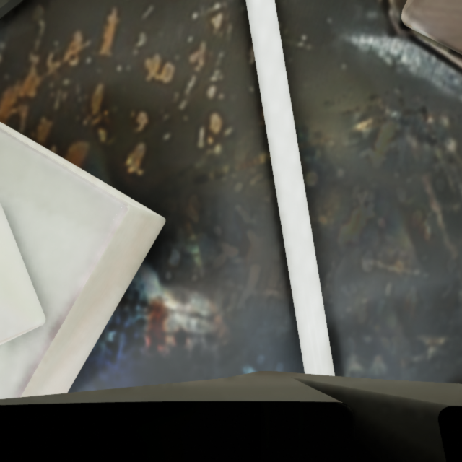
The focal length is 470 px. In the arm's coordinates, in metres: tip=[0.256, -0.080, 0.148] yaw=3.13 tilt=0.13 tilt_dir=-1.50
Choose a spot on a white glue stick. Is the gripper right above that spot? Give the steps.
White glue stick: pixel (307, 273)
Where the gripper would land: (248, 315)
Offset right in the image: about 0.020 m
Offset up in the image: about 0.017 m
Image right, in the arm's axes = (cos(yaw), sin(yaw)) = (cos(3.13), sin(3.13)) = (-1.000, 0.012)
Image up, in the arm's axes = (-sin(yaw), cos(yaw)) = (-0.012, -1.000)
Move = offset right * image right + offset up * image up = 0.020 * (-1.000, 0.012) + 0.017 * (-0.012, -1.000) = (-0.020, -0.017) m
Goal = tip + move = (0.256, -0.080) + (-0.020, -0.017) = (0.236, -0.097) m
Length of the move = sqrt((-0.020)^2 + (-0.017)^2) = 0.026 m
Lined up (within 0.02 m)? 0.026 >= 0.02, so no
